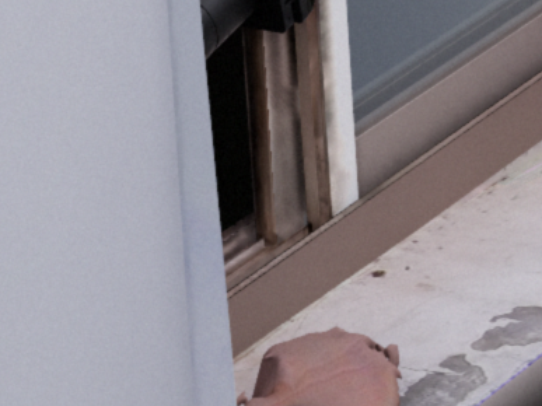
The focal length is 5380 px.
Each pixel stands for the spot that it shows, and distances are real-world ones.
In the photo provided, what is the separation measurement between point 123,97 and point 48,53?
0.101 metres

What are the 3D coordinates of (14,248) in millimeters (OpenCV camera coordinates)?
(-165, 29, 3460)

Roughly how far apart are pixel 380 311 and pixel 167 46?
23.18 inches

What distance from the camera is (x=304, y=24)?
4.097 meters

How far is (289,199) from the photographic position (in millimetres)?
4151

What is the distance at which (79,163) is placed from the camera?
3507 mm

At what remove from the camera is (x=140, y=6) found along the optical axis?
353.9 centimetres

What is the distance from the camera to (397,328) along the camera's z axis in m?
4.085

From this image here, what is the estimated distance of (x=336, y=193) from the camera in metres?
4.152

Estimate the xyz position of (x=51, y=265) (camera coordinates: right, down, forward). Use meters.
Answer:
(-0.143, 0.041, 3.499)

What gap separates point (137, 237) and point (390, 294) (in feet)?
1.924

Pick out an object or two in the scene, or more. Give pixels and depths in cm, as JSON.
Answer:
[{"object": "pinkish cloth", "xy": [329, 378], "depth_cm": 391.7}, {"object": "window track", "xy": [355, 231], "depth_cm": 416.6}]

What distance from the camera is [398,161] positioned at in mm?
4231

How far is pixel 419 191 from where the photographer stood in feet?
13.916

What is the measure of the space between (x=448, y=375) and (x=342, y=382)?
119mm
